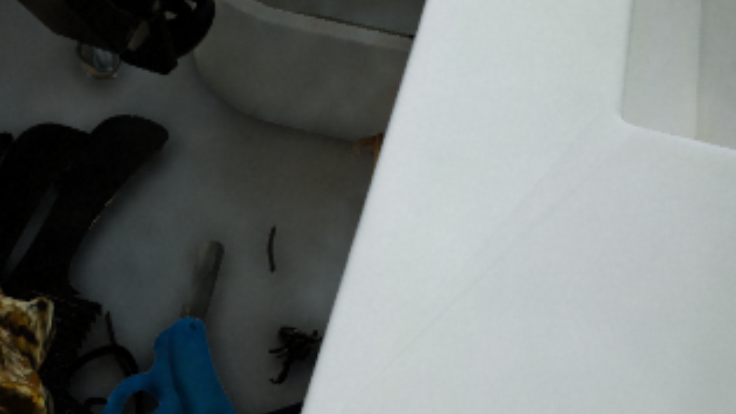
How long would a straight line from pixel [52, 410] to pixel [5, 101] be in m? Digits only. 0.197
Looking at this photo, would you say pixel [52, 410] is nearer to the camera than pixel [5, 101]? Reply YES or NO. YES
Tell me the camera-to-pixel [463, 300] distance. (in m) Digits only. 0.224
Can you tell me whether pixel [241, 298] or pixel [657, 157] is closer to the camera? pixel [657, 157]
